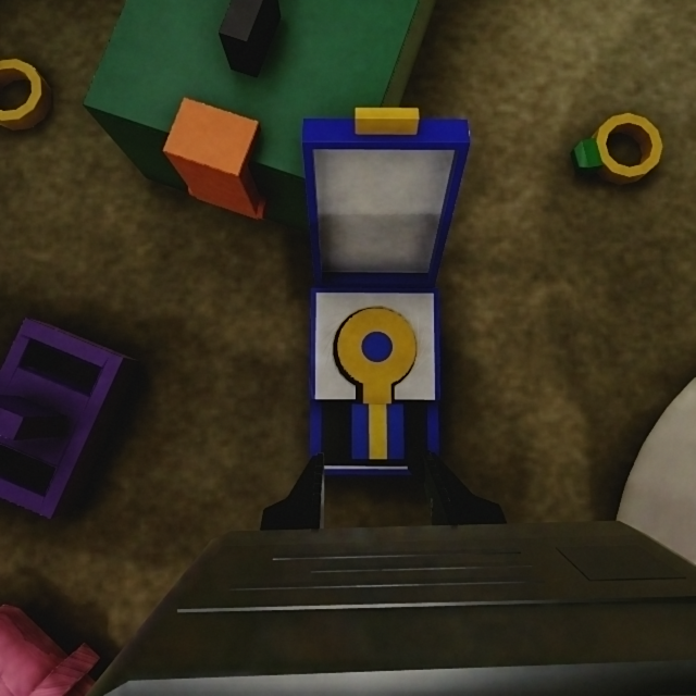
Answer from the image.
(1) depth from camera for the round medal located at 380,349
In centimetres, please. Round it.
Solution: 20 cm.
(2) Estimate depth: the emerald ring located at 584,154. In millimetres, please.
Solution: 223 mm.
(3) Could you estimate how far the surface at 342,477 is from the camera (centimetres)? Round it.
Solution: 22 cm.
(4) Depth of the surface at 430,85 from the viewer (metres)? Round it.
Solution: 0.23 m.
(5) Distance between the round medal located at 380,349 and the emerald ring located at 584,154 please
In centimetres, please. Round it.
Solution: 12 cm.
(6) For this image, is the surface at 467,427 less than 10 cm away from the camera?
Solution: No.
